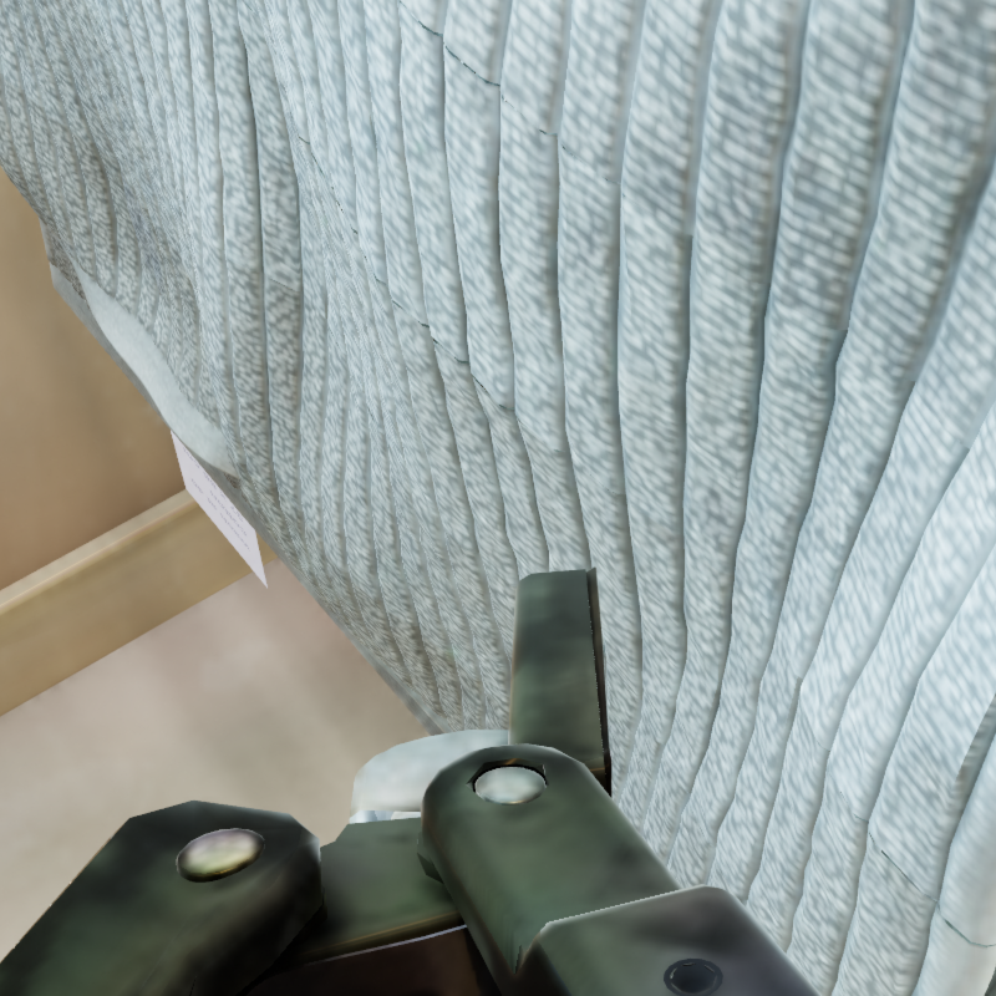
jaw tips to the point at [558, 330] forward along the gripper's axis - 4.9 centimeters
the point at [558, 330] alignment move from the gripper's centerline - left by 2.4 centimeters; up by 1.8 centimeters
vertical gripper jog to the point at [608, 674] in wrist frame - down by 5.4 centimeters
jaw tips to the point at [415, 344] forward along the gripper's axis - 8.7 centimeters
